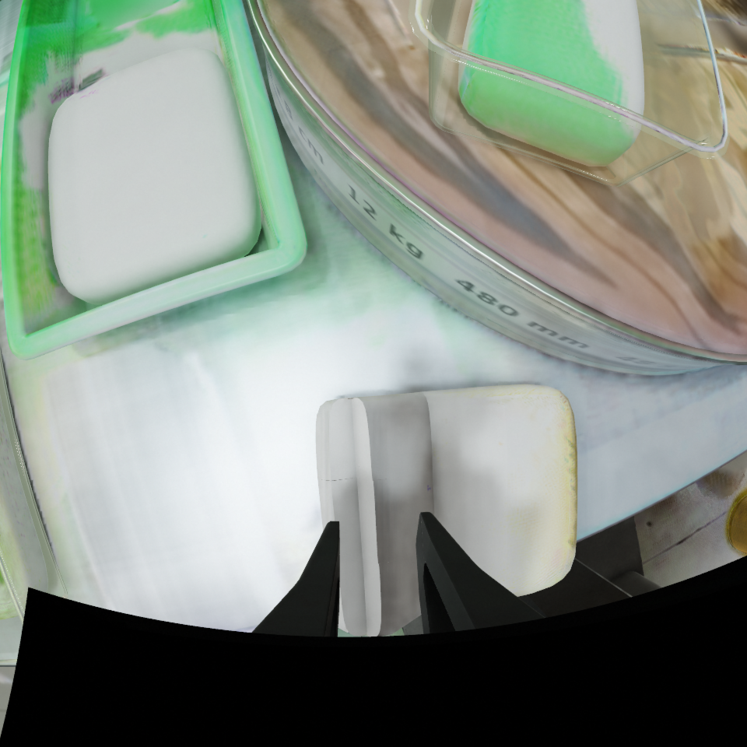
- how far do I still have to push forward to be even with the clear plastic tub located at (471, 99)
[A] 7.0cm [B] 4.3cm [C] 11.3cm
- [A] 7.0cm
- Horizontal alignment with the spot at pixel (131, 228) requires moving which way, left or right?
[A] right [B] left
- [B] left
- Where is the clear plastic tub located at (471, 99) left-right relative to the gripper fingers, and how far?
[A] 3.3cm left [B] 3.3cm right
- [B] 3.3cm right
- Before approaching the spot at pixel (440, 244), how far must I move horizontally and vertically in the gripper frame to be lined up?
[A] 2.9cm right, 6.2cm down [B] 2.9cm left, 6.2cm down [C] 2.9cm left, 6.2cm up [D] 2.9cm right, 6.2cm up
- [D] 2.9cm right, 6.2cm up
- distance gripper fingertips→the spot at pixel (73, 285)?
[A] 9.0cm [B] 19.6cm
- [B] 19.6cm
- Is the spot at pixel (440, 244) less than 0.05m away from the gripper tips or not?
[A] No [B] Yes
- [A] No
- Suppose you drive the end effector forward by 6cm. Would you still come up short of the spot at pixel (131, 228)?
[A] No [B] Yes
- [B] Yes
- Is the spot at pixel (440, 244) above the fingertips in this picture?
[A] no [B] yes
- [B] yes
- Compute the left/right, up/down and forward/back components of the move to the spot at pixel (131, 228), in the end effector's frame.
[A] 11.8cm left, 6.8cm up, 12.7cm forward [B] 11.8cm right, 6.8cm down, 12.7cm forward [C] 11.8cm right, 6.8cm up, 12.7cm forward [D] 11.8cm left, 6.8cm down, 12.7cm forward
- [A] 11.8cm left, 6.8cm up, 12.7cm forward
